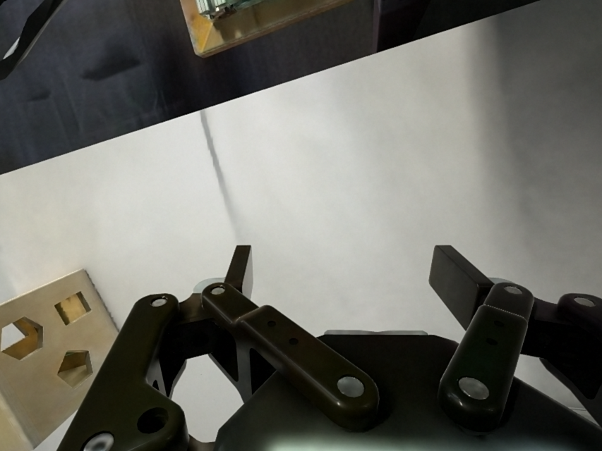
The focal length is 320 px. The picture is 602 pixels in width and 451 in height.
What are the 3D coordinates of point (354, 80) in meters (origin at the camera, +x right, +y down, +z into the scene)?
(0.046, -0.129, 0.291)

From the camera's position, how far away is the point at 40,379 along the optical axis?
0.321 meters

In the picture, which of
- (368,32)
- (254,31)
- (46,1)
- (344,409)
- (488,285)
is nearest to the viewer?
(344,409)

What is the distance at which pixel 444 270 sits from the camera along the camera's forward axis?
14.7cm

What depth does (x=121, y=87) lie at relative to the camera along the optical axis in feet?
4.781

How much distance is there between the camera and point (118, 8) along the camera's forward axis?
1.368m

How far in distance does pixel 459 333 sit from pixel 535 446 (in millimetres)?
292

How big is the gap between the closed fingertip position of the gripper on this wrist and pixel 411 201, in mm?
164

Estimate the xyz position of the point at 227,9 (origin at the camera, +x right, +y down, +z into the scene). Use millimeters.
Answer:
(-94, -273, 404)

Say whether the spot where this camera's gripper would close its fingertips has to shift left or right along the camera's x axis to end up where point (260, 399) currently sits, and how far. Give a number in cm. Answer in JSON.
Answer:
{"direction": "left", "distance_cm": 2.8}

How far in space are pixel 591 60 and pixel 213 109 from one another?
1.022 feet

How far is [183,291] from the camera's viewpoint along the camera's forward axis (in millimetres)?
385

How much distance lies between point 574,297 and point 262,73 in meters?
1.395

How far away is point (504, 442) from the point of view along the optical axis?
0.066 metres

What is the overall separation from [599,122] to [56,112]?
79.60 inches

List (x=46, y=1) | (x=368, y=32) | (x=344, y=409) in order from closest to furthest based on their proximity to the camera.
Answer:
(x=344, y=409), (x=46, y=1), (x=368, y=32)

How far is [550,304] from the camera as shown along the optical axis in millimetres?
117

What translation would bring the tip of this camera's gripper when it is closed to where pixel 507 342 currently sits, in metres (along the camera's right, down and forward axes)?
(0.033, 0.016, -0.086)

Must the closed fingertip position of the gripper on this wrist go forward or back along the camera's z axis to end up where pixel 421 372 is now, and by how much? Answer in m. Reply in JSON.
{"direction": "back", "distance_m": 0.088}

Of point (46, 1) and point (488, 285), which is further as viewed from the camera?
point (488, 285)

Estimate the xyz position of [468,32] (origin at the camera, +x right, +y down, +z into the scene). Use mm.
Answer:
(132, -153, 267)

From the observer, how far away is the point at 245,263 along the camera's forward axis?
0.436ft

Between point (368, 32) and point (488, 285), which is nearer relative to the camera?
point (488, 285)

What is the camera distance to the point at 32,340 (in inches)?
17.13

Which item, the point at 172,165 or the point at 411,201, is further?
the point at 172,165

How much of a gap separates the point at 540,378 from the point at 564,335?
28.2 cm

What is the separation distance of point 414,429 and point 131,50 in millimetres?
1758
